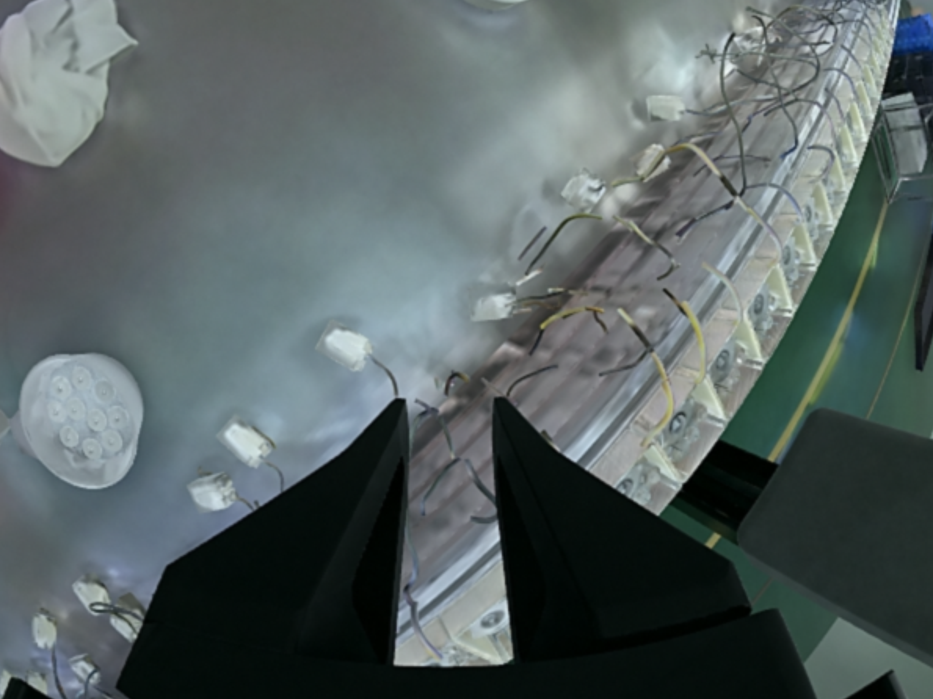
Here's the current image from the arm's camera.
Prompt: What three-part shift, in the hand's frame, reaches the white crumpled tissue located at (49,52)?
Response: Left: 0.288 m, then up: 0.144 m, then forward: 0.171 m.

Prompt: To get the tool pointing straight at the point at (494,612), which way do I go and by how much?
Response: Right: 0.023 m, then down: 0.169 m.

Prompt: how far to the point at (24,141) from the fingertips
Response: Around 0.324 m.

Prompt: If the gripper moves 0.04 m in the direction it points, is it still short of the point at (494,612), or not? True or false?
Response: False.

